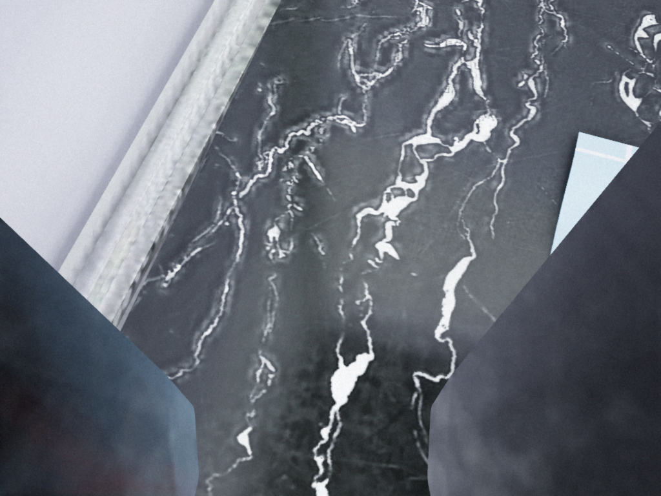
| additional distance the spot at pixel 585,90 beyond the spot at pixel 179,383 | 8.4 cm |
| the spot at pixel 298,139 depth value | 40.4 cm |
| distant one of the spot at pixel 527,466, the spot at pixel 452,239 | the spot at pixel 452,239 |
| straight-line distance the spot at pixel 635,323 to the spot at pixel 298,139 | 37.3 cm |
| larger camera distance the spot at pixel 635,323 or the spot at pixel 384,70 | the spot at pixel 384,70 |
| measured distance the spot at pixel 585,90 to the spot at pixel 452,239 | 12.8 cm |
